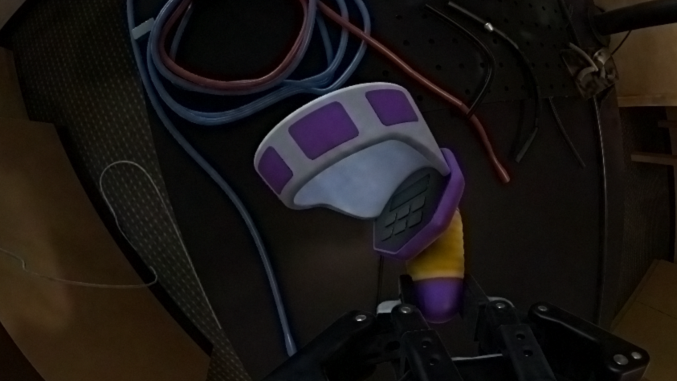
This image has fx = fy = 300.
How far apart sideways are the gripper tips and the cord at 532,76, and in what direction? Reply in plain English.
The sideways correction needed to align the end effector with the cord at 532,76 is 0.128 m right.
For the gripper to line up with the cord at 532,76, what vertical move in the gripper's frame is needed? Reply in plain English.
The vertical component of the cord at 532,76's offset from the gripper axis, in the wrist image, is 0.163 m up.
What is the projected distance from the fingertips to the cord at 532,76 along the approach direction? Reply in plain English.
Depth-wise, along the approach, the cord at 532,76 lies in front of the fingers by 0.136 m.
